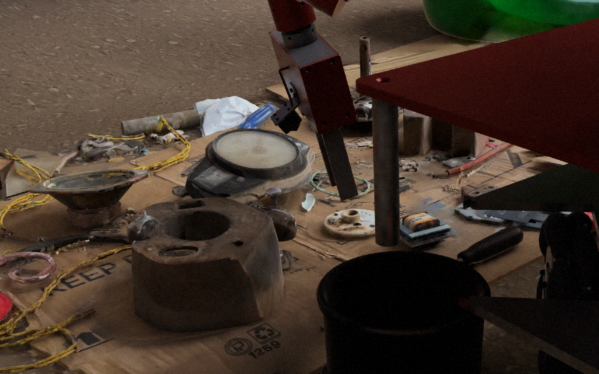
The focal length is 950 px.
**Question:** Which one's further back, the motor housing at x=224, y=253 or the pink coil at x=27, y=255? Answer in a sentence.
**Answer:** Given the motor housing at x=224, y=253 and the pink coil at x=27, y=255, the farther one from the lens is the pink coil.

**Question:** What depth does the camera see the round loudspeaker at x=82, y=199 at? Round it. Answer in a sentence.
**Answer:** From where the picture was taken, the round loudspeaker at x=82, y=199 is about 110 cm away.

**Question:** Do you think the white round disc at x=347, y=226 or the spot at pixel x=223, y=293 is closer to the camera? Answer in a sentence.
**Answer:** Looking at the white round disc at x=347, y=226 and the spot at pixel x=223, y=293, what sits nearer the lens is the spot at pixel x=223, y=293.

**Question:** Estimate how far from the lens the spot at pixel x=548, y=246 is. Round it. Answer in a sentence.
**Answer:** The spot at pixel x=548, y=246 appears at a camera distance of 77 cm.

